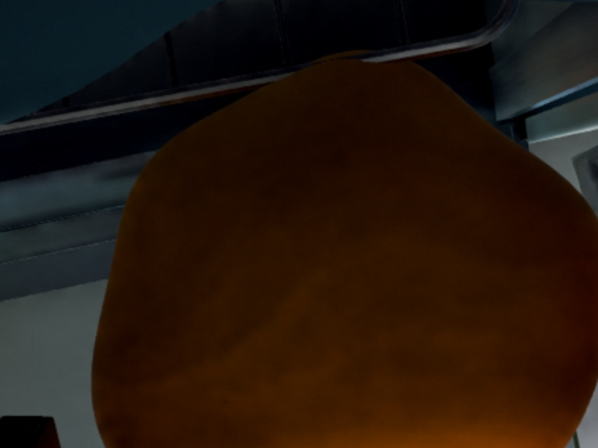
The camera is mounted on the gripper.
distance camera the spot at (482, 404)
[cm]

approx. 9.0 centimeters

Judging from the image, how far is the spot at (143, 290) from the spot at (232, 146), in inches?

approx. 1.0 inches

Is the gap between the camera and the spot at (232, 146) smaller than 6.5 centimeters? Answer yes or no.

no

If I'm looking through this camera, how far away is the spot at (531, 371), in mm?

approx. 92 millimeters

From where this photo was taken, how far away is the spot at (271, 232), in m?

approx. 0.089 meters

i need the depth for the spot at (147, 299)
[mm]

approx. 93 millimeters

